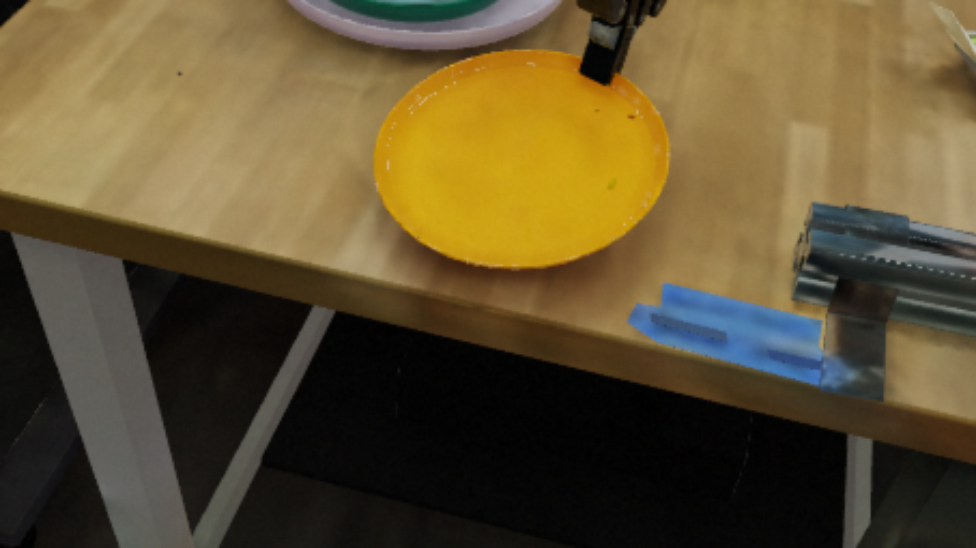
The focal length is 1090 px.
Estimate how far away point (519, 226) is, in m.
0.630
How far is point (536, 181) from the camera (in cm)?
64.9
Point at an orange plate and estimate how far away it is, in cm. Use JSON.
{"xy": [467, 157], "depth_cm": 66.3}
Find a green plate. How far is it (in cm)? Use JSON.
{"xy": [362, 7], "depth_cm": 80.5}
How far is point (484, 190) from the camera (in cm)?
64.8
